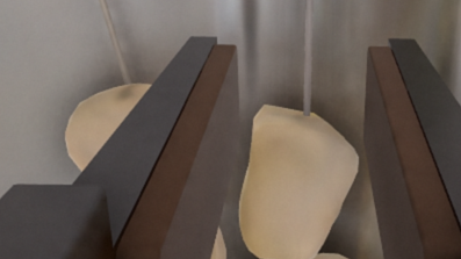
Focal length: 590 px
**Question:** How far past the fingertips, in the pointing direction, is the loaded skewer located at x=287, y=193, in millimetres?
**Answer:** 38

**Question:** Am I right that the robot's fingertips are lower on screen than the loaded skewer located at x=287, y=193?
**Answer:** no

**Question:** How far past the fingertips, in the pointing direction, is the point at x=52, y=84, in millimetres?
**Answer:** 54

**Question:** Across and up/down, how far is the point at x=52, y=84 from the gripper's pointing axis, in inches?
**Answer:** 2.4 to the left and 0.8 down

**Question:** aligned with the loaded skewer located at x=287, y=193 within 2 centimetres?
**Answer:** no

